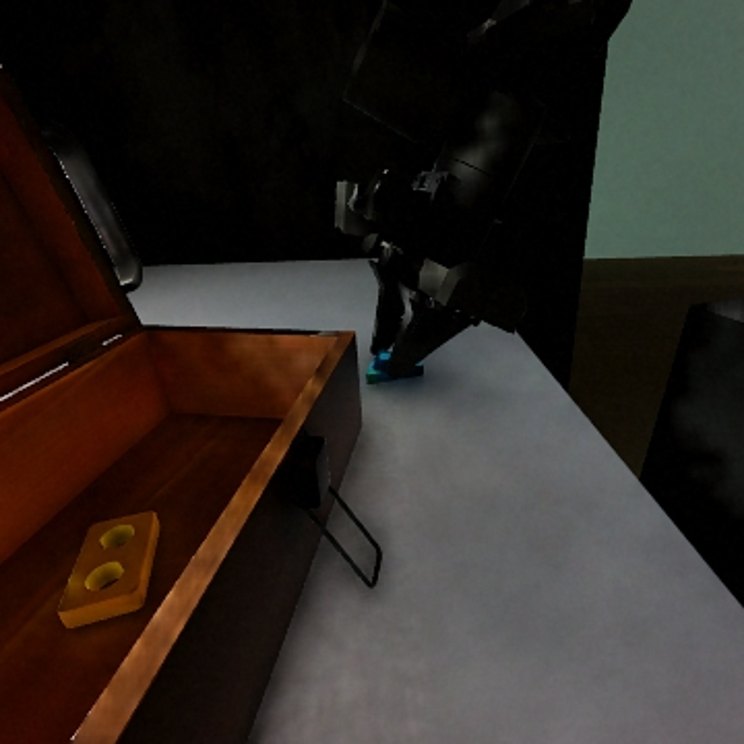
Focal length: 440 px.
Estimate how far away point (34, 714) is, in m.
0.135
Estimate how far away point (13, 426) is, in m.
0.188
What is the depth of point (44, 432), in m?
0.202
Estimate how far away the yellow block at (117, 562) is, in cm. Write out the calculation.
True span ≈ 4.5 cm
Edges: (94, 621), (136, 514)
Apparent span = sqrt((136 - 94)^2 + (621 - 514)^2) = 115 px
Distance from the camera = focal length * true span / apparent span = 440 * 4.5 / 115 = 17.2 cm
